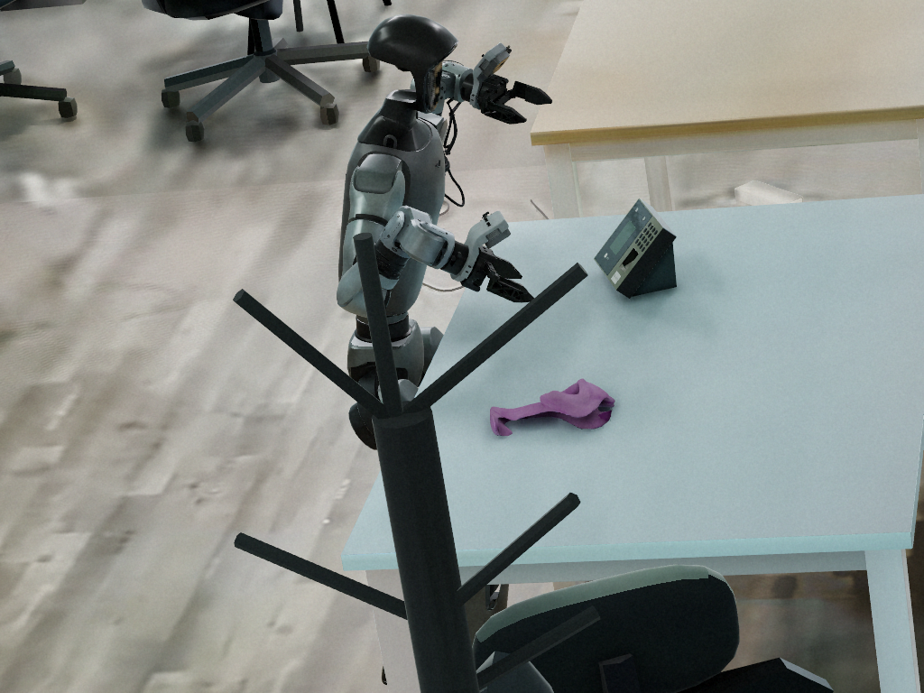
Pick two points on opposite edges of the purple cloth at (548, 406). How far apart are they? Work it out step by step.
True size ~ 18.9 cm
Endpoints: (490, 411), (614, 401)
Size in the image = sqrt((614 - 490)**2 + (411 - 401)**2) = 124 px
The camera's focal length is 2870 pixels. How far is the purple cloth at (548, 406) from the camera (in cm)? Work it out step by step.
Distance from the camera = focal length * true size / size in the image = 2870 * 18.9 / 124 = 437.4 cm
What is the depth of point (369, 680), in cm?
520.7
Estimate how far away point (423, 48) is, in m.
4.485
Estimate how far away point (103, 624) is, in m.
5.552
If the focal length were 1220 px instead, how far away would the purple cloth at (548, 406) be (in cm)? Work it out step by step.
Distance from the camera = focal length * true size / size in the image = 1220 * 18.9 / 124 = 186.0 cm
